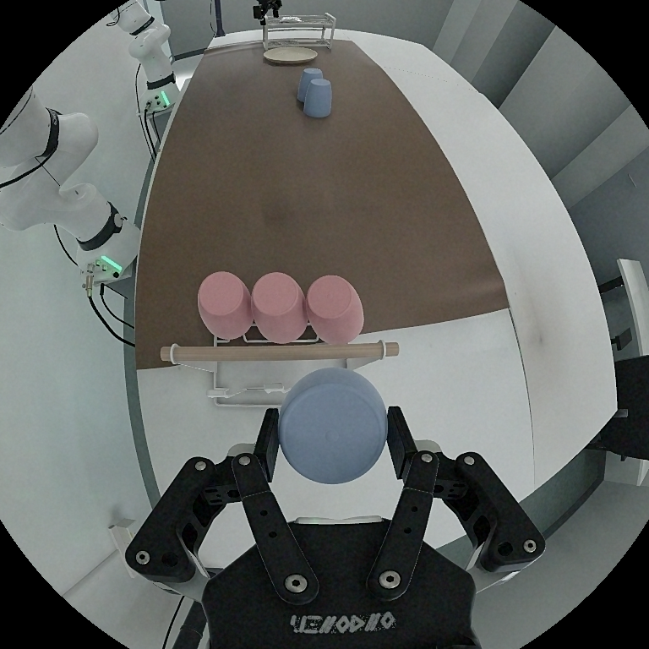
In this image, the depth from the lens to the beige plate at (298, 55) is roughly 27.2 inches.
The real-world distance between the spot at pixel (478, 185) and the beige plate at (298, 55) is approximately 37.3 inches.
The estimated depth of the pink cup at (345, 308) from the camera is 11.2 inches.
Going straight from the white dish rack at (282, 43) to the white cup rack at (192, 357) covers 55.7 inches.
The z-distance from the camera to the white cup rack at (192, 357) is 9.3 inches.
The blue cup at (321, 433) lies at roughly 4.7 inches from the camera.
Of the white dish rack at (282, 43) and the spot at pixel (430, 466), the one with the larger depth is the white dish rack at (282, 43).
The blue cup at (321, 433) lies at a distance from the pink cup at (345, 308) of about 7.2 inches.
